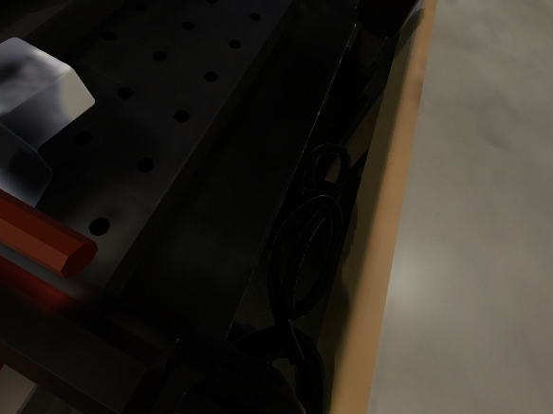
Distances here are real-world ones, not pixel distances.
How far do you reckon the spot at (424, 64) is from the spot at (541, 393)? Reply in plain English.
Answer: The distance is about 16.9 centimeters.
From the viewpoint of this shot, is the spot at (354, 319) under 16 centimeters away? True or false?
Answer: True
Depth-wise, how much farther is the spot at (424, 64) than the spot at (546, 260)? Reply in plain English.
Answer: That's about 4.1 centimeters.
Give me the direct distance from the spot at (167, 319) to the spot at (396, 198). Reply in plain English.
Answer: Around 10.6 centimeters, point to point.
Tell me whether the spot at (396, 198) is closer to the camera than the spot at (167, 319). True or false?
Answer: False
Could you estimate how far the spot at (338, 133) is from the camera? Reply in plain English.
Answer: 24.8 centimeters, roughly.
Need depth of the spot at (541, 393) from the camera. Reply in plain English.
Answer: Somewhere near 9.0 centimeters.
